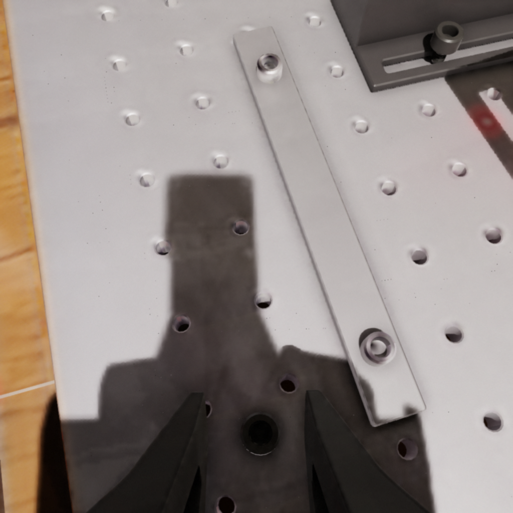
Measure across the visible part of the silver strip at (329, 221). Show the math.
Real size ~ 1.5 cm
Edge pixels: (301, 232), (348, 215)
Size in pixels = sqrt((348 - 301)**2 + (232 - 215)**2) = 50 px
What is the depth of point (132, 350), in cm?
14.6
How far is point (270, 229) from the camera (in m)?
0.16
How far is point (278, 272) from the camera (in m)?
0.15
